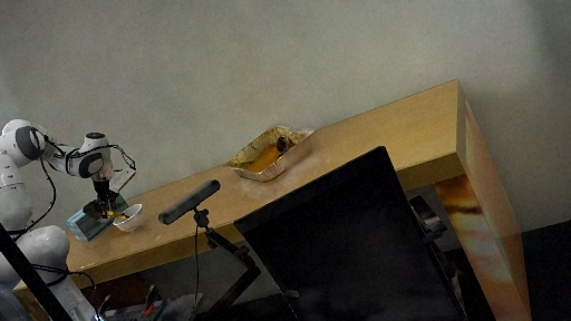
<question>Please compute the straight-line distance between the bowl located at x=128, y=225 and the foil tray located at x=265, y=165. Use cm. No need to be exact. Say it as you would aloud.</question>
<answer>fifty-seven centimetres</answer>
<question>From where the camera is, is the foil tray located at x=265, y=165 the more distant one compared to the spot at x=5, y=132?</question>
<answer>yes</answer>
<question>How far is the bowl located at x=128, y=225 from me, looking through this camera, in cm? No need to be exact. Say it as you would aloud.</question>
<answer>two hundred forty-three centimetres</answer>
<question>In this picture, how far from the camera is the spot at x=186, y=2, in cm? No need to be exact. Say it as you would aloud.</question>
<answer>two hundred thirty-eight centimetres</answer>
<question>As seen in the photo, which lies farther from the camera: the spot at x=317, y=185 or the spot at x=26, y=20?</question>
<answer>the spot at x=26, y=20</answer>
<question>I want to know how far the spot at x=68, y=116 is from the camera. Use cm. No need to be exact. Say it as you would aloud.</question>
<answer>two hundred seventy-seven centimetres</answer>
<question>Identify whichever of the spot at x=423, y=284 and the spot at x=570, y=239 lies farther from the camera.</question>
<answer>the spot at x=570, y=239</answer>
